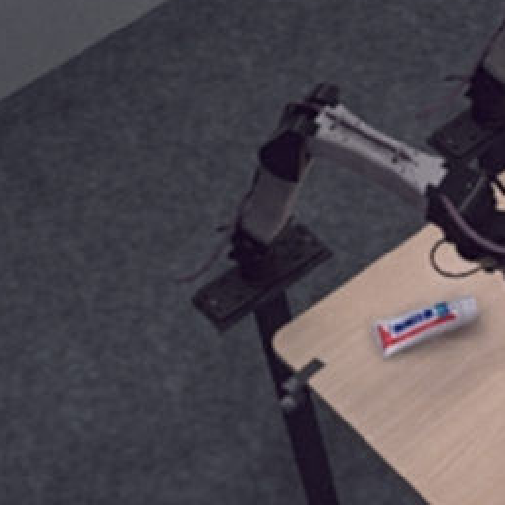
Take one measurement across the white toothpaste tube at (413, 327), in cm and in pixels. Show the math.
Physical size ≈ 15.3 cm
Edges: (377, 340), (477, 307)
Size in the image = √((477 - 377)² + (340 - 307)²) = 105 px
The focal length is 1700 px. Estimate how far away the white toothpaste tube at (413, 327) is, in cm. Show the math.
Distance = focal length × physical size / size in the image = 1700 × 15.3 / 105 = 247.7 cm
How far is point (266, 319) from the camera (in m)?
2.607
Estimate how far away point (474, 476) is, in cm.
232.5
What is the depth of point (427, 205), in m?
2.147
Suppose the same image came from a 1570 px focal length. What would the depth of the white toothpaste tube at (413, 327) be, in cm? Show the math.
Distance = focal length × physical size / size in the image = 1570 × 15.3 / 105 = 228.8 cm
